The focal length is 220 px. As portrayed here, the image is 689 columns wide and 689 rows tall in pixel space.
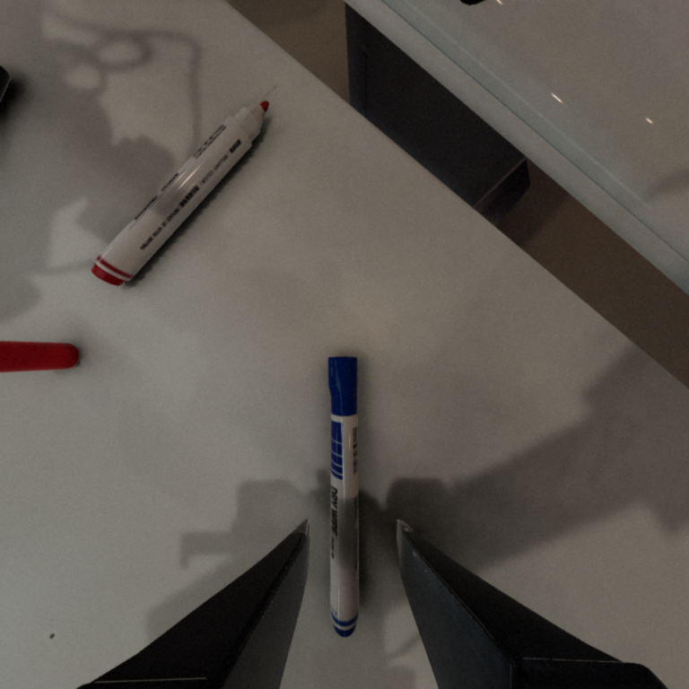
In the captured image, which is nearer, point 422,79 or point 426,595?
point 426,595

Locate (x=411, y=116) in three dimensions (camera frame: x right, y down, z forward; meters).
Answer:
(0.101, -0.345, 0.326)

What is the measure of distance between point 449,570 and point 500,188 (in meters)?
1.062

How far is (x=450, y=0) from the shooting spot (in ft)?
0.458

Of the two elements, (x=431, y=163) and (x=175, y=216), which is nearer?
(x=175, y=216)

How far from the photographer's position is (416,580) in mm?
82

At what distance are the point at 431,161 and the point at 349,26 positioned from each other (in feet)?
0.657

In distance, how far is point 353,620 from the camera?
0.361ft

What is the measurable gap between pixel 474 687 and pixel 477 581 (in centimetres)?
2.0

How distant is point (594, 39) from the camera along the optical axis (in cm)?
13.4

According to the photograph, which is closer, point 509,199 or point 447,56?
point 447,56

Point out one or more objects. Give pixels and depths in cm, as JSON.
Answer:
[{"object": "marker", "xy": [340, 527], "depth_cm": 11.0}]

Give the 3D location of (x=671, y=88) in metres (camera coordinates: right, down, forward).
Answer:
(0.202, -0.158, 0.133)

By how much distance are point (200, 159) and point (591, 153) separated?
0.802ft

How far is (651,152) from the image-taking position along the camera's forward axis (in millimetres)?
135

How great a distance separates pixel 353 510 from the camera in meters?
0.112

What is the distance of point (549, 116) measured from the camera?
0.470 feet

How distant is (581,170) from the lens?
149 millimetres
